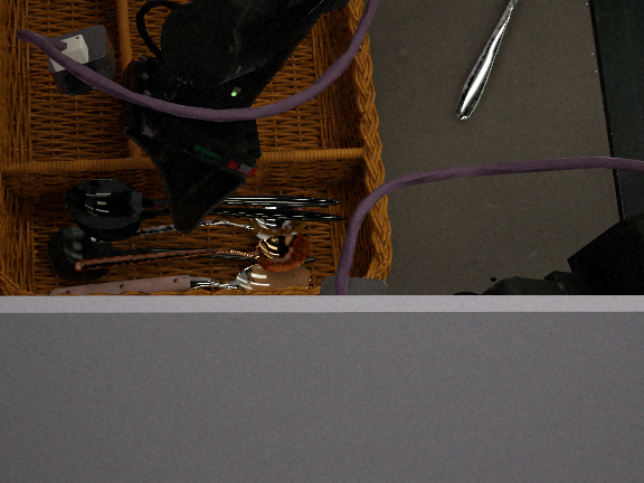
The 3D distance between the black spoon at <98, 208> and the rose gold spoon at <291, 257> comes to 0.5 ft.
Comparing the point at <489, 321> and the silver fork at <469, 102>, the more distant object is the silver fork at <469, 102>.
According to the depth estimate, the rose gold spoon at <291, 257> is 5.2 ft from the camera.
